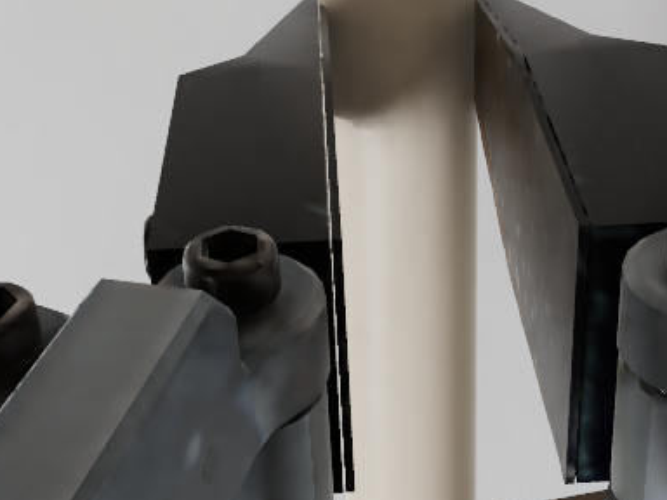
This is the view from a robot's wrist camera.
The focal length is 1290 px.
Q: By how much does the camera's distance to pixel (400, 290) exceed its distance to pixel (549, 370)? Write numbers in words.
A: Forty-two millimetres.
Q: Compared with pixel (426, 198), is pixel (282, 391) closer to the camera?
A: Yep.
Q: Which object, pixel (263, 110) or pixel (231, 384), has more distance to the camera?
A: Pixel (263, 110).
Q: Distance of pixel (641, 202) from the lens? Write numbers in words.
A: Eighty millimetres.
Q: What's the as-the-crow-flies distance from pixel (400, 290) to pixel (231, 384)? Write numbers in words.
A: Seventy-three millimetres.
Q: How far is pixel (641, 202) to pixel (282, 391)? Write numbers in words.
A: Twenty-six millimetres.
